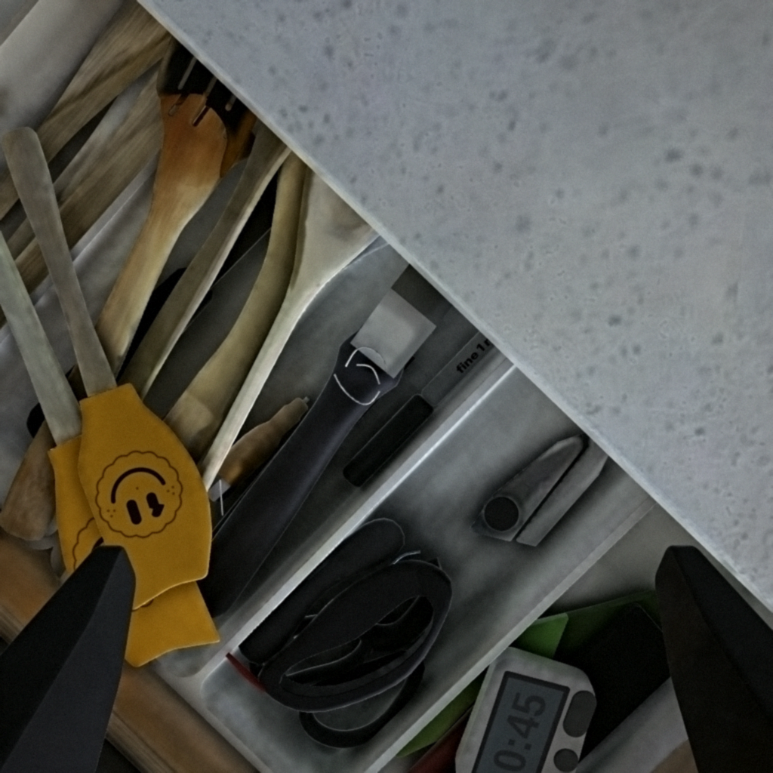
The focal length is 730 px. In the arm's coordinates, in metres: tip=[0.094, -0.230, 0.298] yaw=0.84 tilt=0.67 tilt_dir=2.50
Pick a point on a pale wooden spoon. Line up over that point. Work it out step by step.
Pale wooden spoon: pixel (322, 213)
Spot straight below the gripper: (422, 408)
Offset right in the picture ≈ -0.044 m
Offset up in the picture ≈ 0.091 m
Picture right, in the arm's axes = (cos(yaw), sin(yaw)) = (cos(0.84), sin(0.84)) = (0.667, 0.745)
Picture up, in the arm's axes = (-sin(yaw), cos(yaw)) = (-0.745, 0.667)
Move = offset right * picture right + offset up * picture up = -0.044 * (0.667, 0.745) + 0.091 * (-0.745, 0.667) = (-0.097, 0.028) m
Target = tip + move = (0.094, -0.230) + (-0.097, 0.028) = (-0.003, -0.202) m
Length of the move = sqrt((-0.097)^2 + 0.028^2) = 0.101 m
Lined up already (within 0.02 m)? 0.101 >= 0.02, so no
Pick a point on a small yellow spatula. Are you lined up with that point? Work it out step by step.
Small yellow spatula: pixel (149, 504)
Spot straight below the gripper: (422, 408)
Offset right in the picture ≈ -0.123 m
Offset up in the picture ≈ -0.040 m
Picture right, in the arm's axes = (cos(yaw), sin(yaw)) = (cos(0.84), sin(0.84)) = (0.667, 0.745)
Picture up, in the arm's axes = (-sin(yaw), cos(yaw)) = (-0.745, 0.667)
Move = offset right * picture right + offset up * picture up = -0.123 * (0.667, 0.745) + (-0.040) * (-0.745, 0.667) = (-0.052, -0.118) m
Target = tip + move = (0.094, -0.230) + (-0.052, -0.118) = (0.042, -0.348) m
Length of the move = sqrt((-0.052)^2 + (-0.118)^2) = 0.129 m
Lined up (within 0.02 m)? 0.129 >= 0.02, so no
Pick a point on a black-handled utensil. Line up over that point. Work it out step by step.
Black-handled utensil: pixel (408, 308)
Spot straight below the gripper: (422, 408)
Offset right in the picture ≈ -0.007 m
Offset up in the picture ≈ 0.049 m
Picture right, in the arm's axes = (cos(yaw), sin(yaw)) = (cos(0.84), sin(0.84)) = (0.667, 0.745)
Picture up, in the arm's axes = (-sin(yaw), cos(yaw)) = (-0.745, 0.667)
Move = offset right * picture right + offset up * picture up = -0.007 * (0.667, 0.745) + 0.049 * (-0.745, 0.667) = (-0.041, 0.027) m
Target = tip + move = (0.094, -0.230) + (-0.041, 0.027) = (0.053, -0.203) m
Length of the move = sqrt((-0.041)^2 + 0.027^2) = 0.049 m
Lined up already (within 0.02 m)? 0.049 >= 0.02, so no
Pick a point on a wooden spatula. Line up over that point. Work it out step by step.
Wooden spatula: pixel (185, 147)
Spot straight below the gripper: (422, 408)
Offset right in the picture ≈ -0.111 m
Offset up in the picture ≈ 0.124 m
Picture right, in the arm's axes = (cos(yaw), sin(yaw)) = (cos(0.84), sin(0.84)) = (0.667, 0.745)
Picture up, in the arm's axes = (-sin(yaw), cos(yaw)) = (-0.745, 0.667)
Move = offset right * picture right + offset up * picture up = -0.111 * (0.667, 0.745) + 0.124 * (-0.745, 0.667) = (-0.166, 0.000) m
Target = tip + move = (0.094, -0.230) + (-0.166, 0.000) = (-0.072, -0.230) m
Length of the move = sqrt((-0.166)^2 + 0.000^2) = 0.166 m
Lined up already (within 0.02 m)? 0.166 >= 0.02, so no
